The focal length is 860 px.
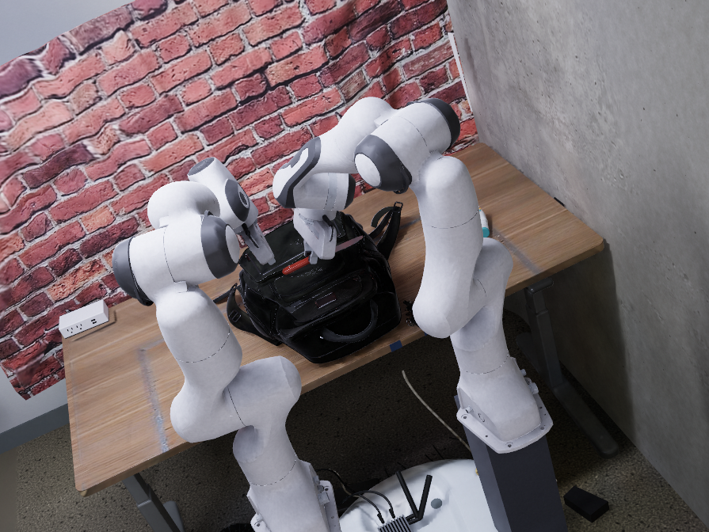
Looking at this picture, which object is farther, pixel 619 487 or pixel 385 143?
pixel 619 487

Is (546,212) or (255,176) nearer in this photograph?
(546,212)

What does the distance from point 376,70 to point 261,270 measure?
761 millimetres

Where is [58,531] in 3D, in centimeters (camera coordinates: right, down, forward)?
(-109.2, 97.9, 318.9)

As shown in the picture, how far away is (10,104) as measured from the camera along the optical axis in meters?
2.285

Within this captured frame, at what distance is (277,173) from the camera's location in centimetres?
189.8

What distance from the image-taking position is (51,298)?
2.615 m

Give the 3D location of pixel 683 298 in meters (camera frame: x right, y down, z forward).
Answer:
(0.764, 0.076, 1.982)

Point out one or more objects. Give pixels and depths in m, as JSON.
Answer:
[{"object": "white box", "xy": [95, 316], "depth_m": 2.593}]

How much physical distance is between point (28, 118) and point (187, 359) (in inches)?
46.24

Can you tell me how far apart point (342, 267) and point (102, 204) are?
782mm

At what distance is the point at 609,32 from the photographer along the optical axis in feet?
5.839

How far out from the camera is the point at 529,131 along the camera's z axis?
8.036ft

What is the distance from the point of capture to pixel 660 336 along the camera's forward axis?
2.198m

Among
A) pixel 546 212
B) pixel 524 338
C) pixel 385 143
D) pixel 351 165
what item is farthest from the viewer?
pixel 524 338

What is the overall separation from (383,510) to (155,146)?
4.034 feet

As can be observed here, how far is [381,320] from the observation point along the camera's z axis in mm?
2148

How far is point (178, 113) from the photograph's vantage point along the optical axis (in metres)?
2.479
